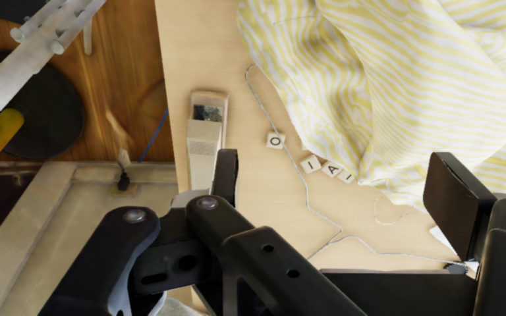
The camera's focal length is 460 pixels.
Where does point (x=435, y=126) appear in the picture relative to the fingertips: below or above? In the picture, point (x=435, y=126) is above the fingertips.
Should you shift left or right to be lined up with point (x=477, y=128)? Right, as far as I can tell.
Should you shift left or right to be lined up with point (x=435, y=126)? Right, as far as I can tell.
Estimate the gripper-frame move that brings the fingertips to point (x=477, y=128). Shift 14.8 cm right, 5.1 cm down and 17.8 cm forward.
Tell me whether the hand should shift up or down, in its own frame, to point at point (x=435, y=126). Move the gripper down.
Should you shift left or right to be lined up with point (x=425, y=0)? Right, as far as I can tell.
